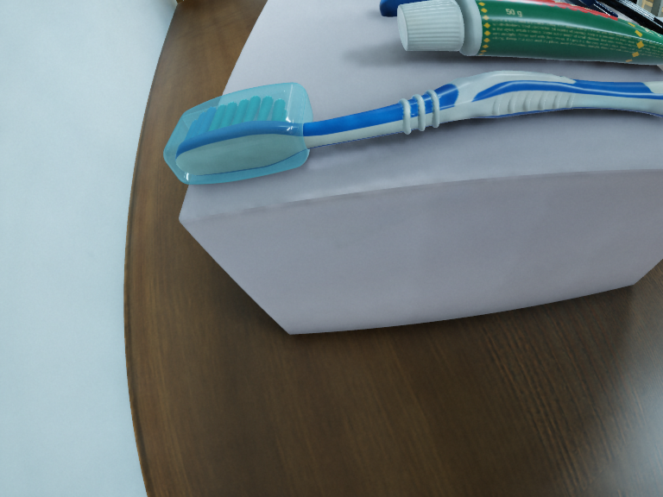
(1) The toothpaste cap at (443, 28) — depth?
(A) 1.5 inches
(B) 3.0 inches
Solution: B
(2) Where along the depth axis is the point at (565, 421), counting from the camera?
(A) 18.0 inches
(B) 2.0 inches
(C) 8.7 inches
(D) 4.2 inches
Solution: D
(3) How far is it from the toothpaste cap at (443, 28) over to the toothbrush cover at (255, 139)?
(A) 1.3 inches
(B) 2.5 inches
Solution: B
